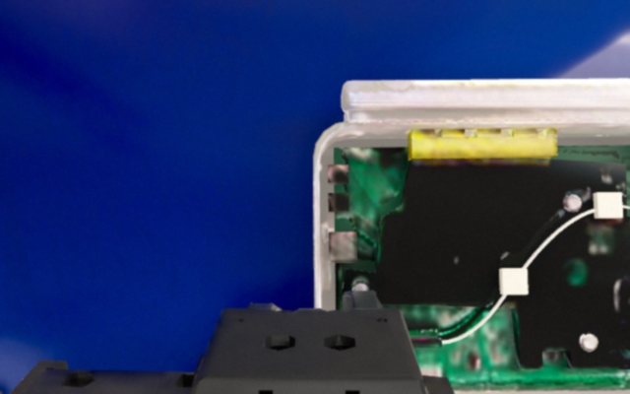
**Question:** Work out how far the point at [608, 222] is from the point at [574, 155]. I need it in centimetres. No need to be exact.
**Answer:** Just about 3 cm.

**Question:** Let me know the depth of the point at [608, 222]. I need it in centimetres. No need to be exact.
**Answer:** Looks like 24 cm.

**Question:** How far into the scene is the point at [376, 269], counting from the camera (centimetres)? No need to be exact.
**Answer:** It's roughly 24 cm from the lens.

**Question:** Check: the point at [495, 197] nearer than 40 cm to camera? Return a boolean.
**Answer:** true

**Question:** How far into the scene is the point at [531, 336], counting from the camera (centimetres)? No need to be exact.
**Answer:** 23 cm or so.

